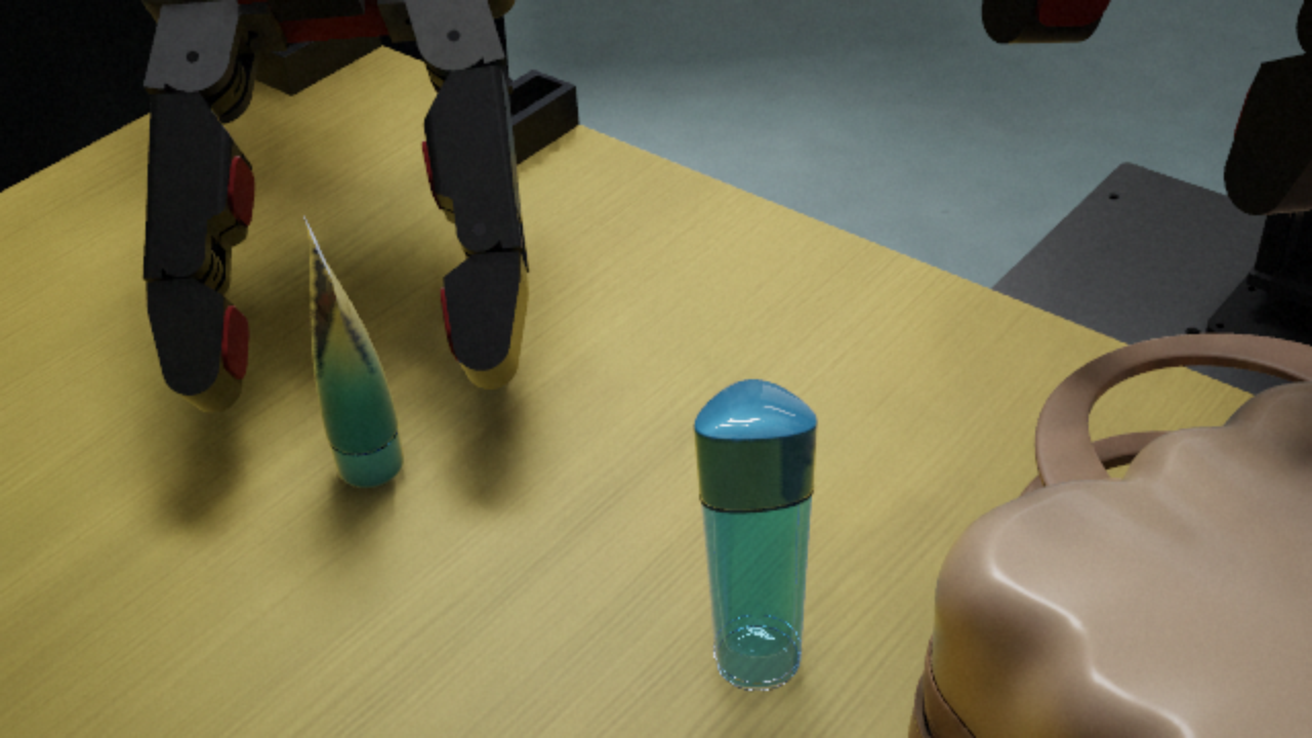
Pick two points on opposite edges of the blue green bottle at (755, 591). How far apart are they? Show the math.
Real span ~ 3.6 cm
Edges: (709, 594), (805, 589)
Apparent span = sqrt((805 - 709)**2 + (594 - 589)**2) = 96 px
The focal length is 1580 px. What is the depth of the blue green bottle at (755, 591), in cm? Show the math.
Distance from the camera = focal length * real span / apparent span = 1580 * 3.6 / 96 = 59.2 cm
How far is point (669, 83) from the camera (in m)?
2.45
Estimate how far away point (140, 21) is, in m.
1.47
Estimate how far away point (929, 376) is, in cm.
76.8
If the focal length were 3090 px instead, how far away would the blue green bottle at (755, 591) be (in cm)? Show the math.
Distance from the camera = focal length * real span / apparent span = 3090 * 3.6 / 96 = 115.9 cm
